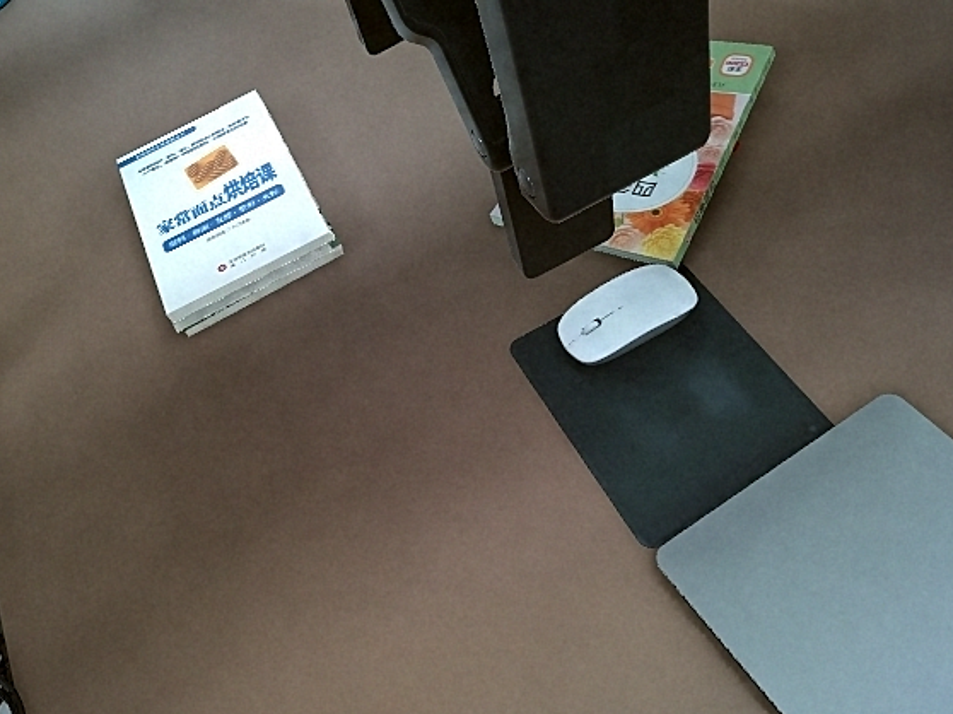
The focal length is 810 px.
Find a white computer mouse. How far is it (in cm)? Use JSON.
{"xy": [643, 304], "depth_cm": 63.8}
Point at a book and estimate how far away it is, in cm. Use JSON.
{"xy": [299, 272], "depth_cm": 77.4}
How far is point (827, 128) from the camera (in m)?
0.712
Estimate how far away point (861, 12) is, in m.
0.770
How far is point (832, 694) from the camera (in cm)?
48.3
